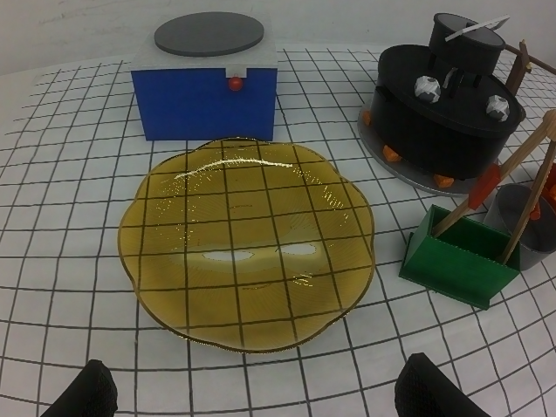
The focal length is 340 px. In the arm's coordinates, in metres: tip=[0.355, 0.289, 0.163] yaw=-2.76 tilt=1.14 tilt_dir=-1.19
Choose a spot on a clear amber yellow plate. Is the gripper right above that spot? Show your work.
Clear amber yellow plate: at (233, 195)
Going straight down, the gripper lands at: (252, 415)
Offset right in the picture ≈ -0.019 m
Offset up in the picture ≈ 0.235 m
Picture right, in the arm's axes = (cos(yaw), sin(yaw)) = (cos(-2.76), sin(-2.76)) = (-0.928, -0.372)
Picture up, in the arm's axes = (-sin(yaw), cos(yaw)) = (0.372, -0.928)
Move = offset right * picture right + offset up * picture up = -0.019 * (-0.928, -0.372) + 0.235 * (0.372, -0.928) = (0.105, -0.211) m
Target = tip + move = (0.355, 0.289) + (0.105, -0.211) = (0.460, 0.078) m
Length of the move = sqrt(0.105^2 + (-0.211)^2) = 0.236 m
Lined up (within 0.02 m)? 0.236 >= 0.02, so no
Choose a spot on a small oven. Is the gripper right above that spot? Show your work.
Small oven: at (464, 49)
Going straight down, the gripper lands at: (252, 415)
Offset right in the picture ≈ 0.251 m
Offset up in the picture ≈ 0.308 m
Picture right, in the arm's axes = (cos(yaw), sin(yaw)) = (cos(-2.76), sin(-2.76)) = (-0.928, -0.372)
Picture up, in the arm's axes = (-sin(yaw), cos(yaw)) = (0.372, -0.928)
Move = offset right * picture right + offset up * picture up = 0.251 * (-0.928, -0.372) + 0.308 * (0.372, -0.928) = (-0.118, -0.379) m
Target = tip + move = (0.355, 0.289) + (-0.118, -0.379) = (0.237, -0.090) m
Length of the move = sqrt((-0.118)^2 + (-0.379)^2) = 0.397 m
Lined up (within 0.02 m)? 0.397 >= 0.02, so no
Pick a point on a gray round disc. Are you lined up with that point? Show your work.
Gray round disc: at (217, 37)
Going straight down, the gripper lands at: (252, 415)
Offset right in the picture ≈ -0.041 m
Offset up in the picture ≈ 0.390 m
Picture right, in the arm's axes = (cos(yaw), sin(yaw)) = (cos(-2.76), sin(-2.76)) = (-0.928, -0.372)
Picture up, in the arm's axes = (-sin(yaw), cos(yaw)) = (0.372, -0.928)
Move = offset right * picture right + offset up * picture up = -0.041 * (-0.928, -0.372) + 0.390 * (0.372, -0.928) = (0.183, -0.347) m
Target = tip + move = (0.355, 0.289) + (0.183, -0.347) = (0.538, -0.058) m
Length of the move = sqrt(0.183^2 + (-0.347)^2) = 0.392 m
Lined up (within 0.02 m)? 0.392 >= 0.02, so no
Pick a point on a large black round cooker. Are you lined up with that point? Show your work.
Large black round cooker: at (451, 153)
Going straight down, the gripper lands at: (252, 415)
Offset right in the picture ≈ 0.242 m
Offset up in the picture ≈ 0.247 m
Picture right, in the arm's axes = (cos(yaw), sin(yaw)) = (cos(-2.76), sin(-2.76)) = (-0.928, -0.372)
Picture up, in the arm's axes = (-sin(yaw), cos(yaw)) = (0.372, -0.928)
Move = offset right * picture right + offset up * picture up = 0.242 * (-0.928, -0.372) + 0.247 * (0.372, -0.928) = (-0.133, -0.319) m
Target = tip + move = (0.355, 0.289) + (-0.133, -0.319) = (0.222, -0.030) m
Length of the move = sqrt((-0.133)^2 + (-0.319)^2) = 0.346 m
Lined up (within 0.02 m)? 0.346 >= 0.02, so no
